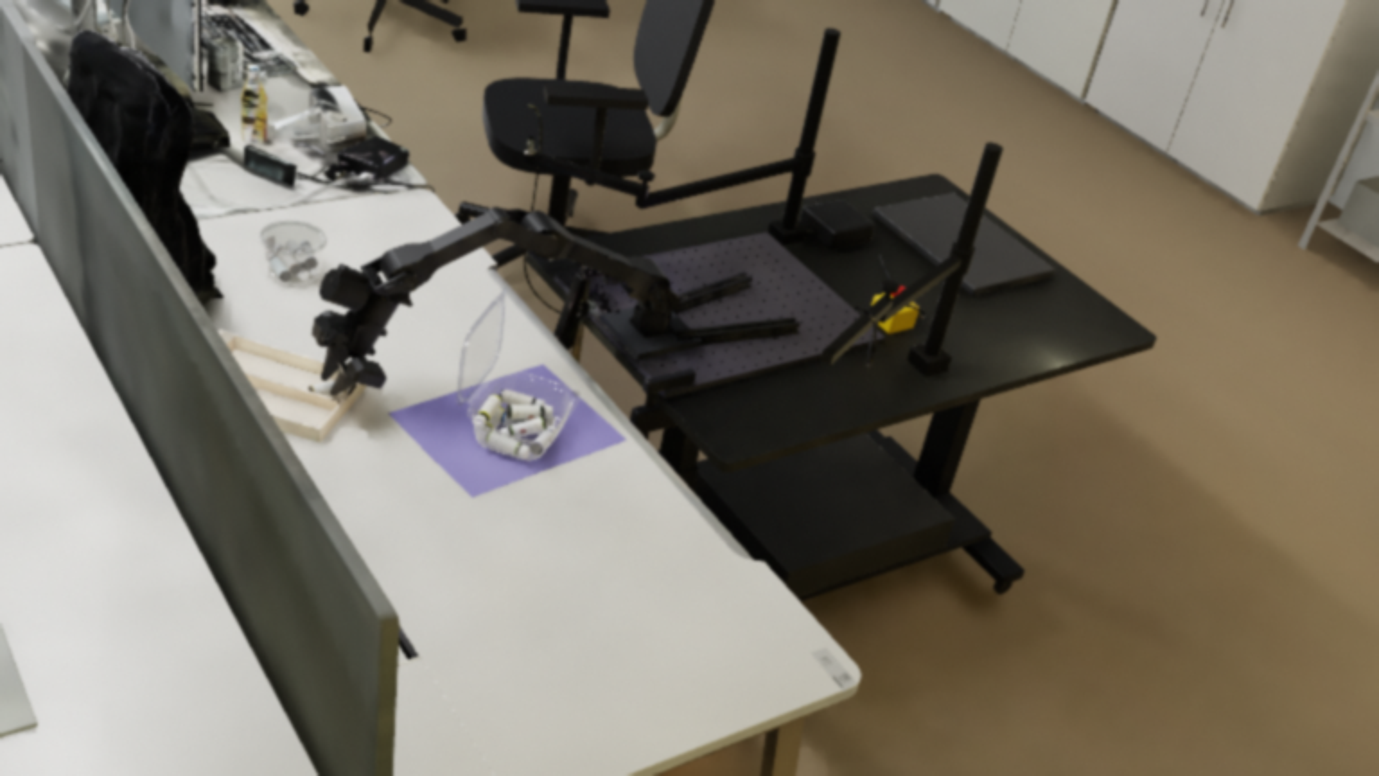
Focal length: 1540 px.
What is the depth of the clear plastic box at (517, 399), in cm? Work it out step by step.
Real size ≈ 22.4 cm
Edge pixels: (468, 334), (549, 441)
Apparent size = √((549 - 468)² + (441 - 334)²) = 134 px
Distance = focal length · real size / apparent size = 1540 · 22.4 / 134 = 257.4 cm
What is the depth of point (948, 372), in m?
3.04
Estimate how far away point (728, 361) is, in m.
2.90
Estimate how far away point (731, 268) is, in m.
3.18
